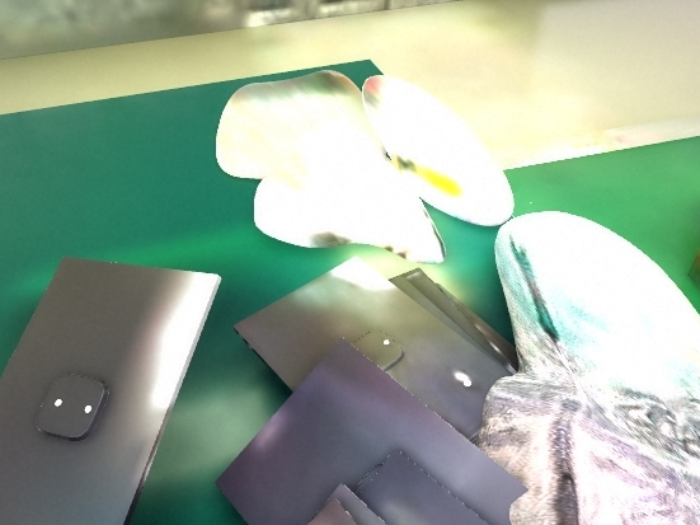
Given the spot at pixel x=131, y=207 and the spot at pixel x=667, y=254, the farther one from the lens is the spot at pixel x=667, y=254.
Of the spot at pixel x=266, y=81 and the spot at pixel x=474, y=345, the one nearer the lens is the spot at pixel x=474, y=345.
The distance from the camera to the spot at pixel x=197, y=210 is 1.2m.
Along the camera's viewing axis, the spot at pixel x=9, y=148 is 1.5m out.
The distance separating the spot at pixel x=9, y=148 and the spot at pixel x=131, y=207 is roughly 0.5m.
